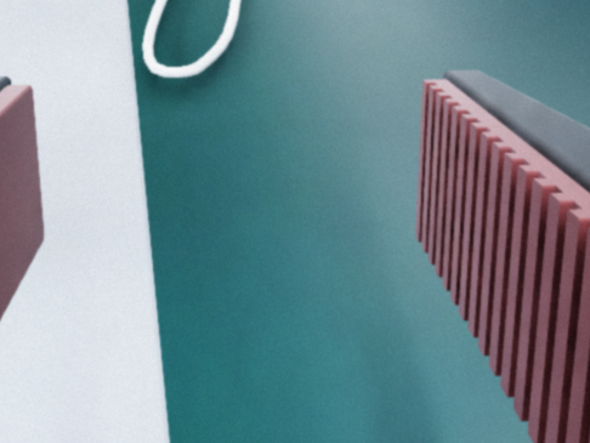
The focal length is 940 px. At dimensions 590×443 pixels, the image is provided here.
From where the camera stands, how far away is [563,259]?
0.234 ft

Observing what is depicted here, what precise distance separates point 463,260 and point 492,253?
0.44 inches

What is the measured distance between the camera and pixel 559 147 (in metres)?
0.084

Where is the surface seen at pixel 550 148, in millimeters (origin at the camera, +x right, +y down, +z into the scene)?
(22, -6, 84)

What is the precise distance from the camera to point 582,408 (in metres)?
0.069

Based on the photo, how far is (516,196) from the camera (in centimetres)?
8.3

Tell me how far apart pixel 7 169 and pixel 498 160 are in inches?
2.11

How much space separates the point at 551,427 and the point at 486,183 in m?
0.027

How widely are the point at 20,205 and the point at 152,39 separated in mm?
153

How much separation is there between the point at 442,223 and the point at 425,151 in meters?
0.013

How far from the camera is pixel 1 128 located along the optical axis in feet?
0.332

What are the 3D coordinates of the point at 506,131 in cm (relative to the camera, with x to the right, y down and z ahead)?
(2.1, -0.9, 9.3)

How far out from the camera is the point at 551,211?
74 millimetres

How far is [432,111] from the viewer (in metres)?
0.115

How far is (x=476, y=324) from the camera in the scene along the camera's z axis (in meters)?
0.098

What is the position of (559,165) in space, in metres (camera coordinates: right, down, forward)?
(0.022, -0.005, 0.081)

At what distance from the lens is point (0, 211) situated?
0.100m

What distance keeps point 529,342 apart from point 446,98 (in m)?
0.039
